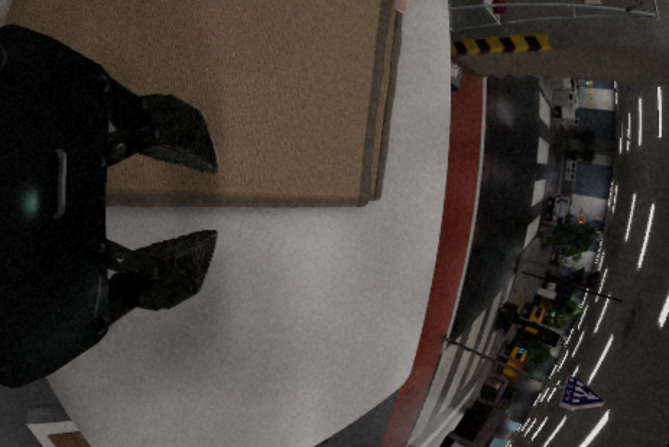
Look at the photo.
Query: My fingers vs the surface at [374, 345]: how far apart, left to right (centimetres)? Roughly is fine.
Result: Approximately 14 centimetres to the right.
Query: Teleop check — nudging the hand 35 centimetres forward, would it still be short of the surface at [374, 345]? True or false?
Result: false
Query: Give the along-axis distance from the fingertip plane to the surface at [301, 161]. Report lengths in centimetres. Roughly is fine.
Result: About 9 centimetres, forward only.
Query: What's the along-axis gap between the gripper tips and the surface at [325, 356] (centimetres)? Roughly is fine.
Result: That'd be 18 centimetres.
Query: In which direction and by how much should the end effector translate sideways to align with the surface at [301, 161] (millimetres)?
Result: Should be 50 millimetres to the right.
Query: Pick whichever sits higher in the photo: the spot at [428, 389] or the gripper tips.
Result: The gripper tips are higher in the photo.
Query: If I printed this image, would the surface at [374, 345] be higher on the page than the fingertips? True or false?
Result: False.
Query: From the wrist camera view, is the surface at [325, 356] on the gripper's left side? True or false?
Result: false
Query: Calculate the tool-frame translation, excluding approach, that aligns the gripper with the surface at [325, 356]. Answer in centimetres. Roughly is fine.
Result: You'd move 7 centimetres to the right and 22 centimetres down.
